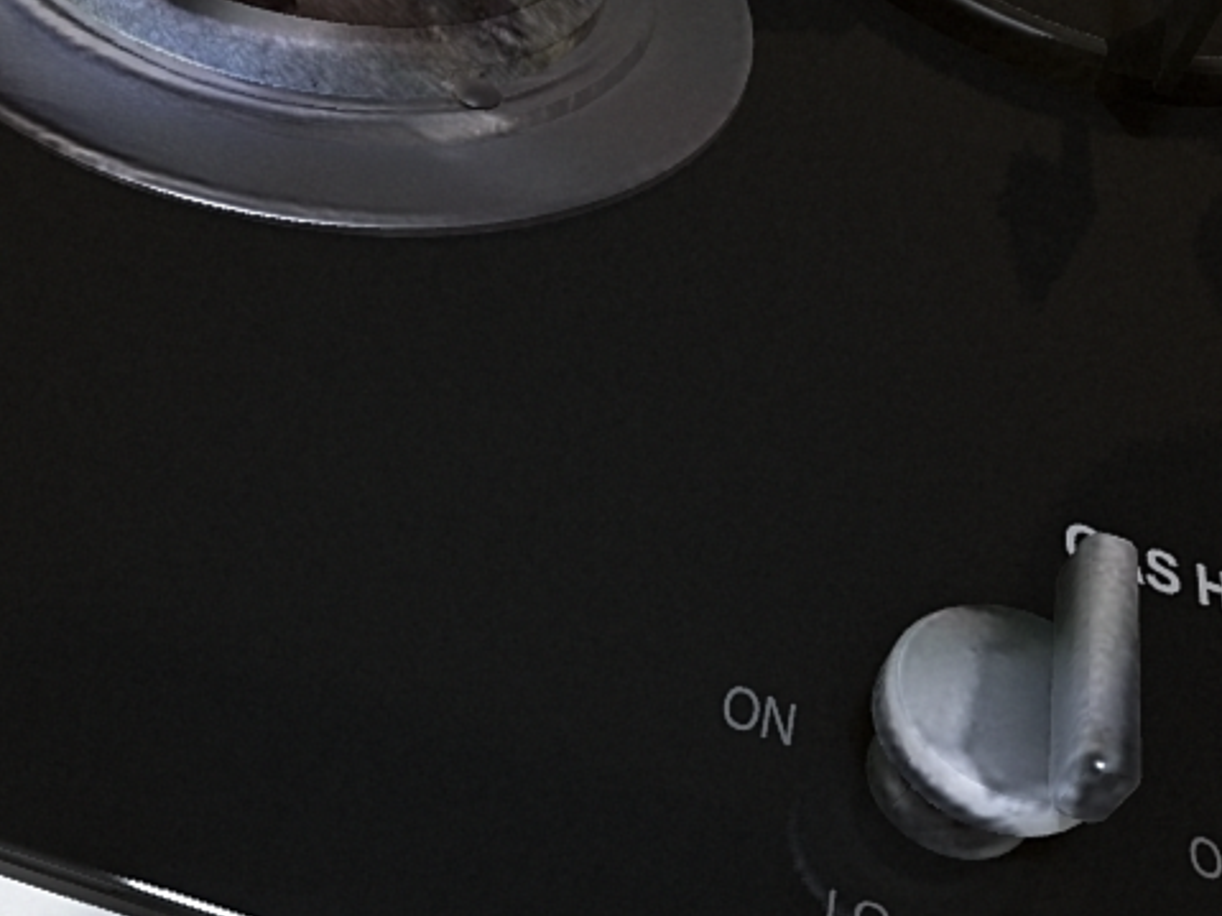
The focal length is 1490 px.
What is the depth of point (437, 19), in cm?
30.1
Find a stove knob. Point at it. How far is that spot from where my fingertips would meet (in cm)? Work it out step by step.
Where the fingertips would meet: at (572, 566), depth ≈ 7.0 cm
Stove knob: at (960, 728), depth ≈ 20.7 cm
Forward = object depth - fingertip depth = 20.7 - 7.0 = 13.7 cm
Right of the fingertips ≈ 5.6 cm
Down from the fingertips ≈ 2.2 cm
Distance = √(forward² + right² + down²) = √(13.7² + 5.6² + 2.2²) = 15.0 cm
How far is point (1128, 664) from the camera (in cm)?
20.6
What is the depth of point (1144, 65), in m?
0.356
